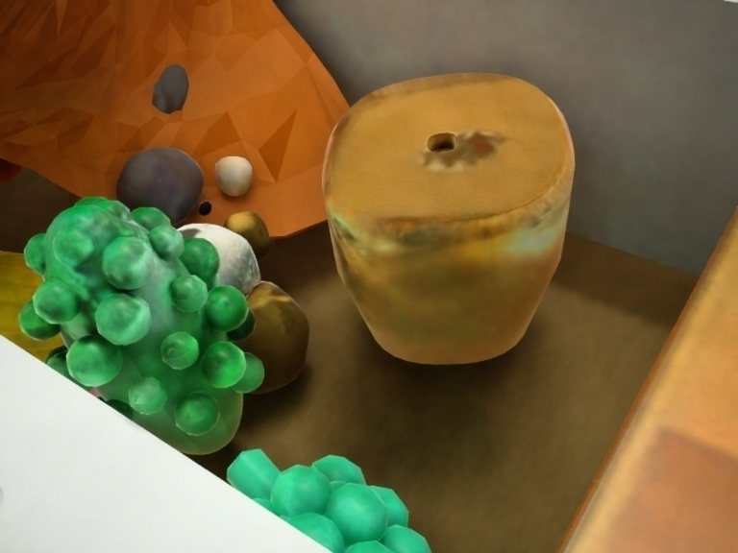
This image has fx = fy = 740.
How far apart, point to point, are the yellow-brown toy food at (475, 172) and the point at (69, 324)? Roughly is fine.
Approximately 3 in.

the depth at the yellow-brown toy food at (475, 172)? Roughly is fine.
Approximately 6 in.

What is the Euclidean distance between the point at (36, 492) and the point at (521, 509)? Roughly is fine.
Approximately 5 in.

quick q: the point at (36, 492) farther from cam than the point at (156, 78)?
No.

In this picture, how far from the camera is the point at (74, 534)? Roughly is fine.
Approximately 3 in.

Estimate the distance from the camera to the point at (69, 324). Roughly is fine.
Approximately 6 in.

